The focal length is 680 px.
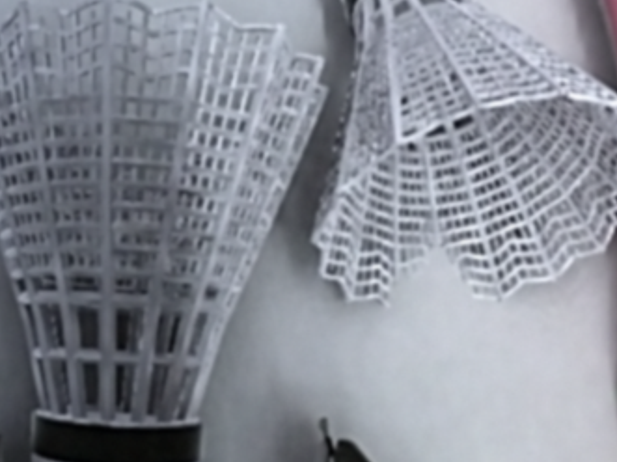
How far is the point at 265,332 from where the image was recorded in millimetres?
125

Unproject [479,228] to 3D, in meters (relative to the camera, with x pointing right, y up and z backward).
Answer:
(0.036, 0.001, -0.140)

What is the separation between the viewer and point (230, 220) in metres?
0.09

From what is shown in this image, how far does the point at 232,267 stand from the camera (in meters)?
0.10

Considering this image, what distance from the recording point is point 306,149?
0.14 meters

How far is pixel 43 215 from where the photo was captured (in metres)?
0.09

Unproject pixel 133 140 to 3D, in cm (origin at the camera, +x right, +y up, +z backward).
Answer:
(-2.2, 1.1, -8.3)

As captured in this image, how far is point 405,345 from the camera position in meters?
0.13

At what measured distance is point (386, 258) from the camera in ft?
0.44

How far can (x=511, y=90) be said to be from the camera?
90mm

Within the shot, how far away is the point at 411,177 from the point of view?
5.56 inches
